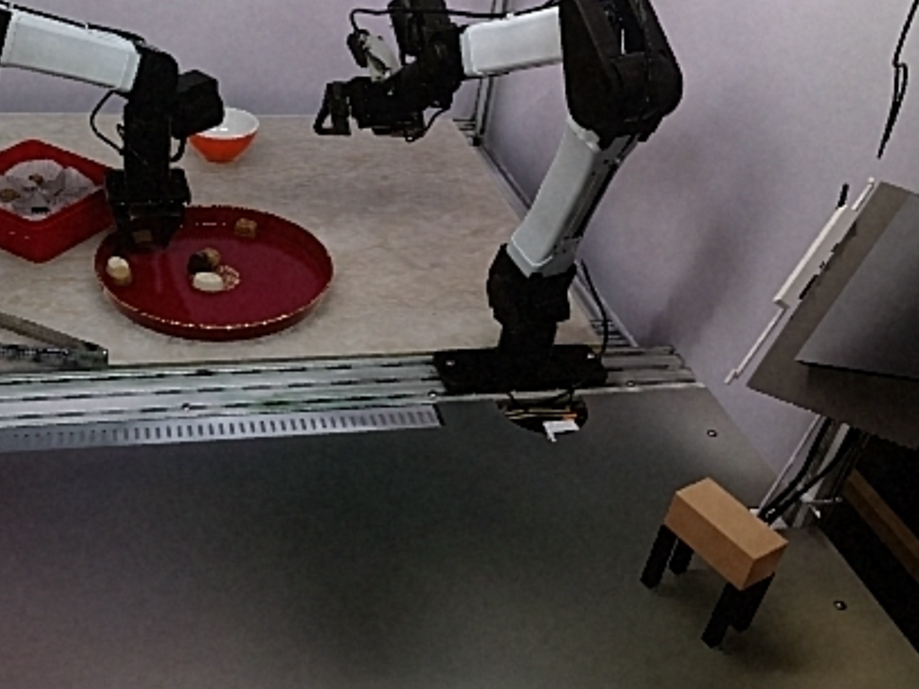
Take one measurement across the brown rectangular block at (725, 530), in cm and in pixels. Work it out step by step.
Real size ~ 5.8 cm
Opposite edges: (702, 558), (745, 507)
Size in the image = sqrt((745 - 702)**2 + (558 - 507)**2) = 67 px
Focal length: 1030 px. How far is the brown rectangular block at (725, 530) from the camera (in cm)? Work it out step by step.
Depth = focal length * real size / size in the image = 1030 * 5.8 / 67 = 89.2 cm
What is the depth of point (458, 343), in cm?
126.7
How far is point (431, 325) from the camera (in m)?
1.294
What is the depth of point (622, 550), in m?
1.001
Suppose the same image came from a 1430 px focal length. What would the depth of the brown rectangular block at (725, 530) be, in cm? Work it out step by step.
Depth = focal length * real size / size in the image = 1430 * 5.8 / 67 = 123.8 cm
